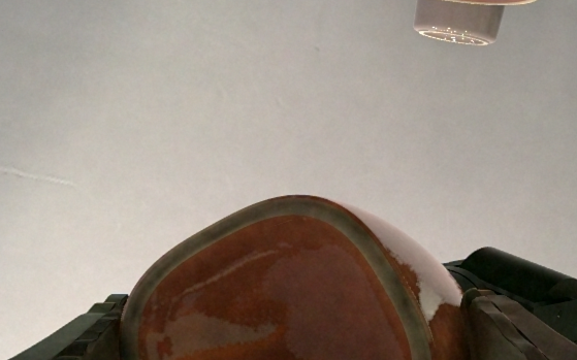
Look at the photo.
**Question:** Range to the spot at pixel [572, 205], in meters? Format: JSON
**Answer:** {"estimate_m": 0.877}

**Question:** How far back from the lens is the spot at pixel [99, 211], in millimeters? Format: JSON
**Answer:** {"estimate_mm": 755}

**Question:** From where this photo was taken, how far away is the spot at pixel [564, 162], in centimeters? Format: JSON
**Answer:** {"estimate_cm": 86.3}

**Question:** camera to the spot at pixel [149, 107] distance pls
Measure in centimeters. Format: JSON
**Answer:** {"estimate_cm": 74.3}

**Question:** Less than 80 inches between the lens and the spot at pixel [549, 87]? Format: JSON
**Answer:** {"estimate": true}

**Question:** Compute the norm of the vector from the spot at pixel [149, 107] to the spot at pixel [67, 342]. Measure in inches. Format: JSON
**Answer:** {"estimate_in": 25.4}

